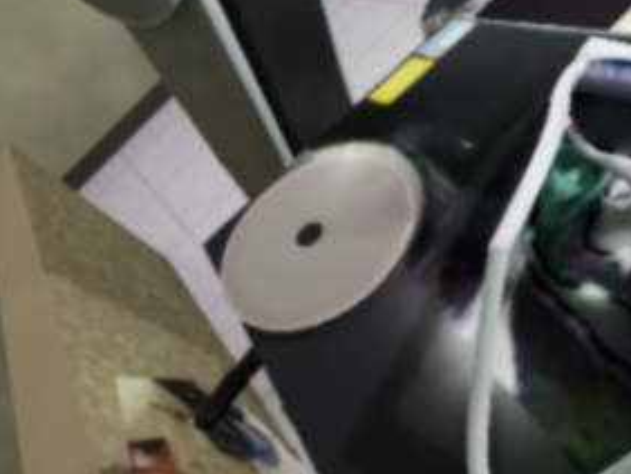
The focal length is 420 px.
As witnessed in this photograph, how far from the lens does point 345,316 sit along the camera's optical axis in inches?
6.56

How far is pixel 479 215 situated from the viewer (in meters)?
0.17

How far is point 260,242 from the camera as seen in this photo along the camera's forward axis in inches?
8.73

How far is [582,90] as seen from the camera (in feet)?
0.60

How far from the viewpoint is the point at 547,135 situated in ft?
0.49

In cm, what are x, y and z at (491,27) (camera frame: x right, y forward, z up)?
(10.0, 24.6, 10.1)

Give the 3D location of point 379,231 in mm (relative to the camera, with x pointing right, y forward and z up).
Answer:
(33, 186, -4)

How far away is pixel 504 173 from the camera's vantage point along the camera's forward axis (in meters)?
0.17

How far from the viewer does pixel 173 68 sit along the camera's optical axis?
529 millimetres

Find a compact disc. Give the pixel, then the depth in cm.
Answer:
(265, 276), 20.4 cm

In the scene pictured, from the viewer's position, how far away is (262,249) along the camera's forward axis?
21.7 cm
